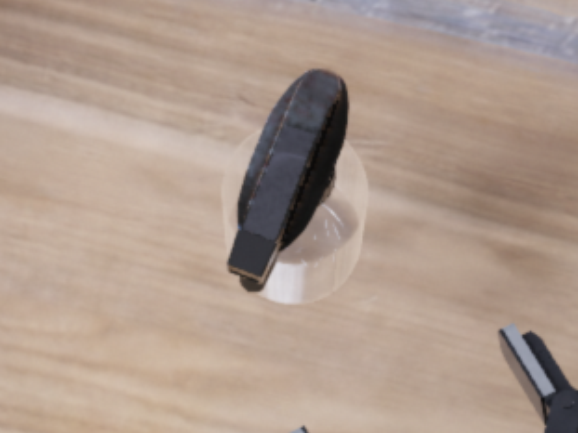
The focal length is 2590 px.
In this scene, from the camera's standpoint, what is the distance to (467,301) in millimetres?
1147

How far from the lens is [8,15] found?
1.177 metres

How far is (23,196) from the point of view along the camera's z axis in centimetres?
115.8

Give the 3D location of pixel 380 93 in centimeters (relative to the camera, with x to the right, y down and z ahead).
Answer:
(4.1, -5.5, 116.9)

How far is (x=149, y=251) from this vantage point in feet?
3.780

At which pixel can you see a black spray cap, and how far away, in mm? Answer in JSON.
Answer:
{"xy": [303, 166], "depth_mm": 975}

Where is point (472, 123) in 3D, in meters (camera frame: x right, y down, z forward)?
(0.083, -0.042, 1.166)

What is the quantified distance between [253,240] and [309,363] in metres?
0.183

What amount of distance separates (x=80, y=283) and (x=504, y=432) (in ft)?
0.650

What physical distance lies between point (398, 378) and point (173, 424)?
0.330 ft

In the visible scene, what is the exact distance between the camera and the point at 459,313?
1146 mm

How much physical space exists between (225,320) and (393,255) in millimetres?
80

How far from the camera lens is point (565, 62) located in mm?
1173

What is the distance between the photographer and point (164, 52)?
117.3 centimetres

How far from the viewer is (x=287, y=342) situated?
114.3cm
